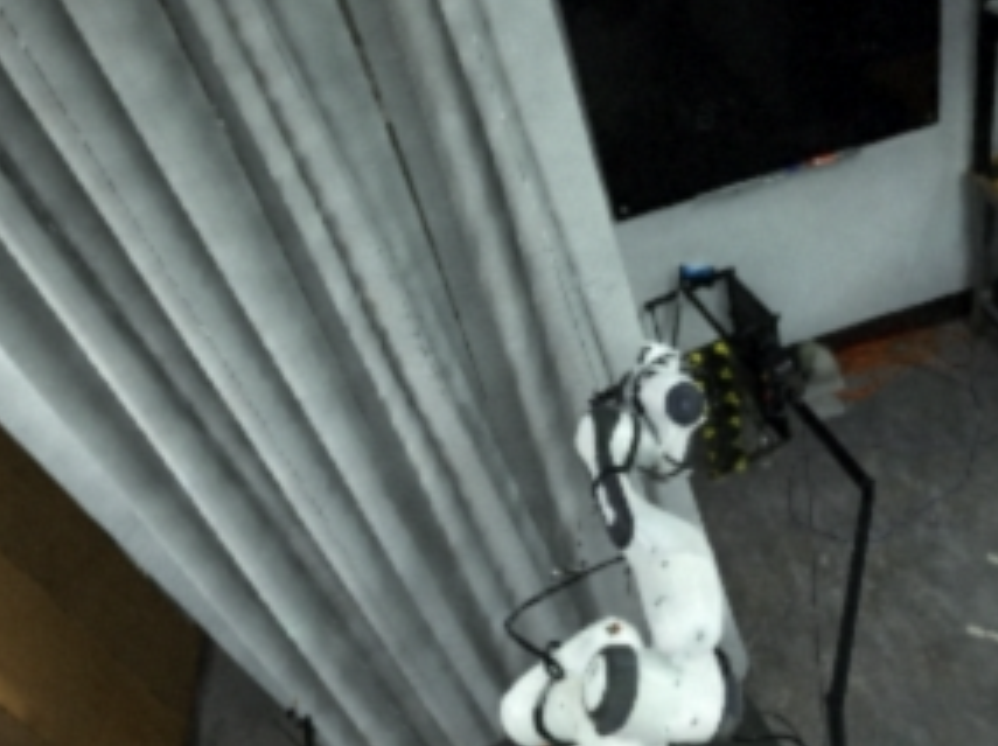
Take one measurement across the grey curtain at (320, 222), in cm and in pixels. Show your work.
True size ≈ 99.1 cm
Edges: (69, 430), (556, 28)
Size in pixels = √((556 - 69)² + (430 - 28)²) = 631 px
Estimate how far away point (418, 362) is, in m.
1.58
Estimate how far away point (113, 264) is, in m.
1.31
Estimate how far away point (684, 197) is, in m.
3.01
